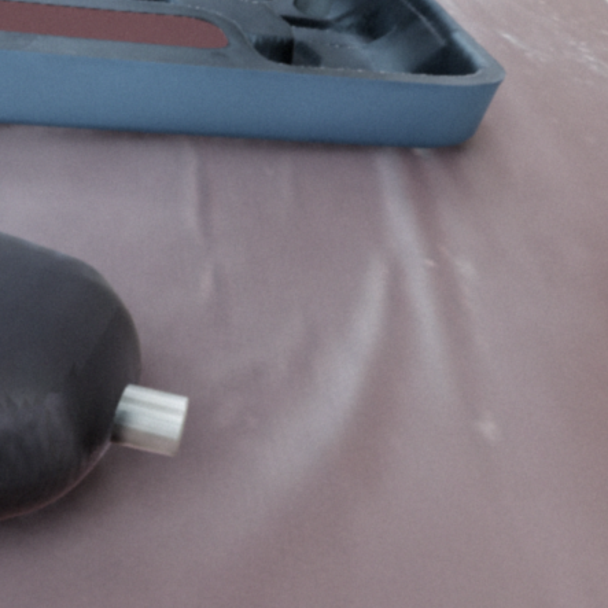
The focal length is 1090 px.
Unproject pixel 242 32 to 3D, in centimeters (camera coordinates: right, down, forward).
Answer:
(-1.8, -7.8, 31.4)

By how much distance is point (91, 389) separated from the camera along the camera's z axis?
0.168 m

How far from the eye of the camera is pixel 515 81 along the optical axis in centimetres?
39.8

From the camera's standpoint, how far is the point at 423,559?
201 millimetres

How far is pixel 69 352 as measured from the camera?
0.166 m

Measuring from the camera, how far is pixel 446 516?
0.212m

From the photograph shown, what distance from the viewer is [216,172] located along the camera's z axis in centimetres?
29.6

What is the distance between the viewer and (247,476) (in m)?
0.207

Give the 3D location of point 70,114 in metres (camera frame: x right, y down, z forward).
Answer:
(-0.063, -0.051, 0.287)

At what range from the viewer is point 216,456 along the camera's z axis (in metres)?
0.209

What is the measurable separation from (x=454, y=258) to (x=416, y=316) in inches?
1.27

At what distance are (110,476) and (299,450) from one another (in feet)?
0.129

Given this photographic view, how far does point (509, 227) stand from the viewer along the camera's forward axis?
0.310m

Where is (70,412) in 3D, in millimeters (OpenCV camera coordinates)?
(-36, 17, 164)

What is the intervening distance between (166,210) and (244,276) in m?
0.031
